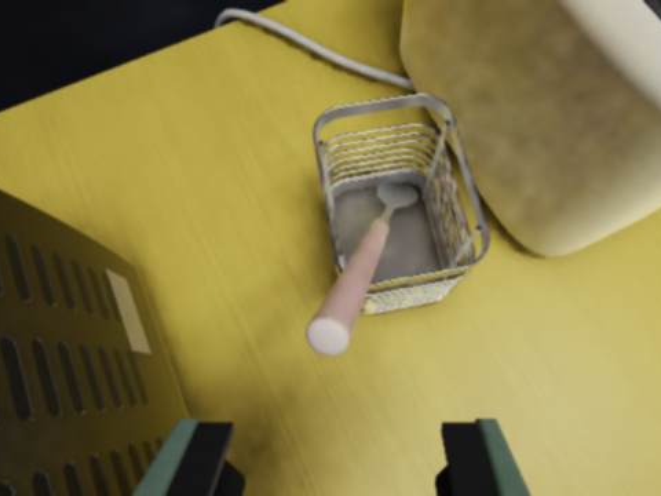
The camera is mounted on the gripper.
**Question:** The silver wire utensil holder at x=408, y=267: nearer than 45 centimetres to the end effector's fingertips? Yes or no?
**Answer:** Yes

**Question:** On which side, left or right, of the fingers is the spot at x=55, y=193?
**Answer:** Left for the spot at x=55, y=193.

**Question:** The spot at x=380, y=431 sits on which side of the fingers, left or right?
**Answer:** Going by the photo, right.

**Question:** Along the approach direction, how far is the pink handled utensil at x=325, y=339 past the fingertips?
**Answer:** About 4.0 centimetres.

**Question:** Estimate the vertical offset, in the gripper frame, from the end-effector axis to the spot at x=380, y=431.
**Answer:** In the gripper's own frame, the vertical correction needed to align with the spot at x=380, y=431 is 13.7 centimetres down.

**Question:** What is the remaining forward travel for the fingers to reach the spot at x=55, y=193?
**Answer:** About 23.2 centimetres, forward only.

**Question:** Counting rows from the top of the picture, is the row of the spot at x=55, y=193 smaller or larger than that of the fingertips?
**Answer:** The row number is smaller for the spot at x=55, y=193.

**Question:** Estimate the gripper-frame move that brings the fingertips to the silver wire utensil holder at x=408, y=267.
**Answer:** The gripper should go 3.4 centimetres right, 5.6 centimetres down and 18.4 centimetres forward.

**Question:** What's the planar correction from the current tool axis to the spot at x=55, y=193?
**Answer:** The in-plane displacement from the gripper axis to the spot at x=55, y=193 amounts to 23.2 centimetres left and 1.8 centimetres down.

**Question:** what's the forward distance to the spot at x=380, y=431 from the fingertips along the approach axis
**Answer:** Approximately 11.5 centimetres.

